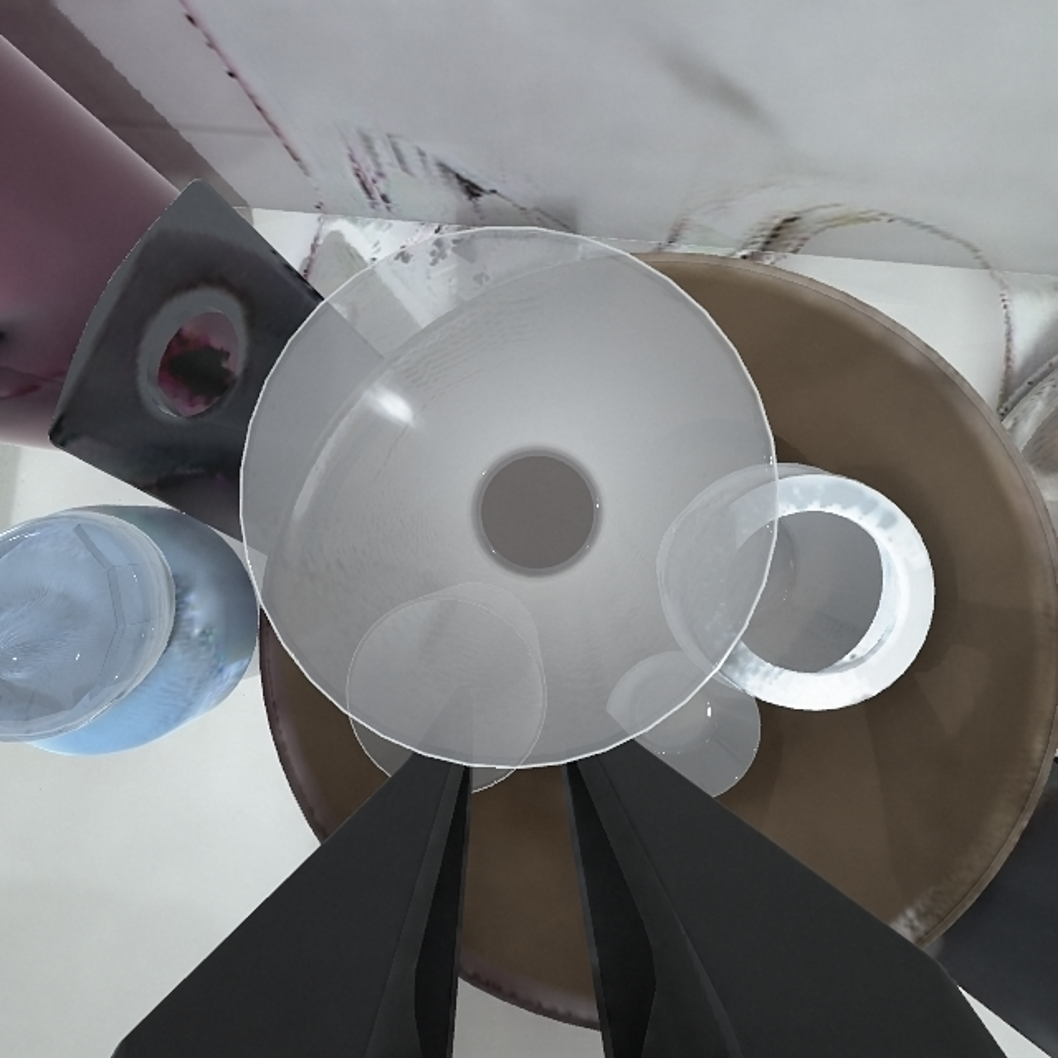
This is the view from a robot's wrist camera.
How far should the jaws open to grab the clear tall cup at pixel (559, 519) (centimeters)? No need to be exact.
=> 6cm
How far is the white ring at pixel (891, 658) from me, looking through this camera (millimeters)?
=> 115mm
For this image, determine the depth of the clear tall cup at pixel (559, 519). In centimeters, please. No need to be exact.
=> 18cm
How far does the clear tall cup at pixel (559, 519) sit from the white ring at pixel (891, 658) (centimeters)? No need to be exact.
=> 11cm
